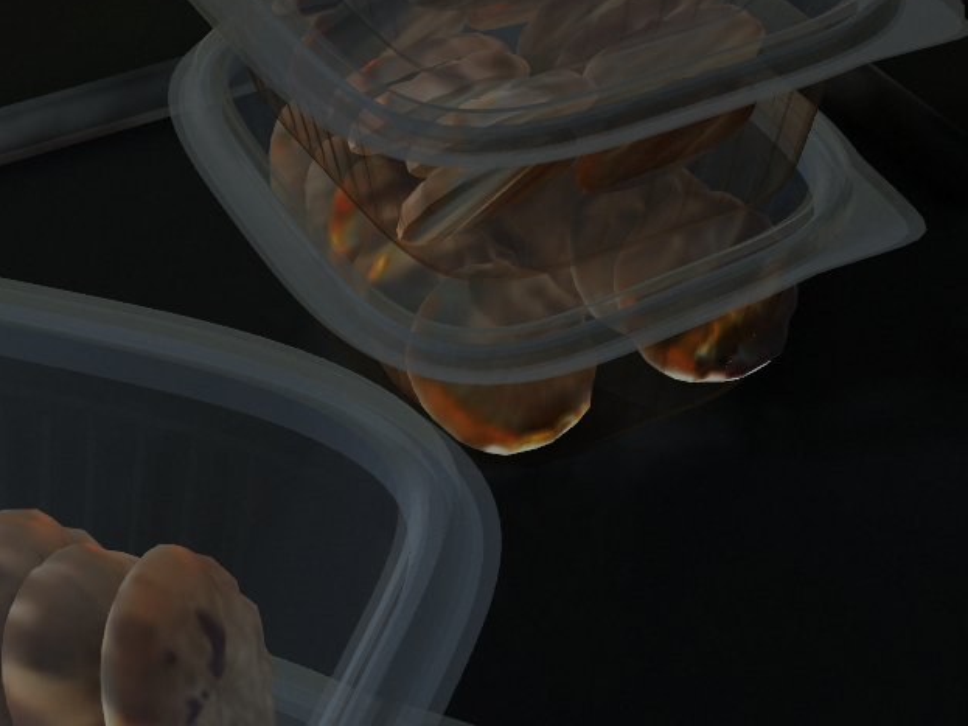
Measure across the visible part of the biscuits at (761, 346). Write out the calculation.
True size ≈ 2.2 cm
Edges: (736, 379), (797, 303)
Apparent size = √((797 - 736)² + (379 - 303)²) = 97 px
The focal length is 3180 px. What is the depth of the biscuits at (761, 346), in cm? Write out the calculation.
Depth = focal length · true size / apparent size = 3180 · 2.2 / 97 = 72.1 cm
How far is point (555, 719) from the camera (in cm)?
61.1
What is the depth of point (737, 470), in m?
0.672
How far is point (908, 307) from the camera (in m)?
0.719
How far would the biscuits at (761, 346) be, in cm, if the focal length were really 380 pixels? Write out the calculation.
Depth = focal length · true size / apparent size = 380 · 2.2 / 97 = 8.6 cm
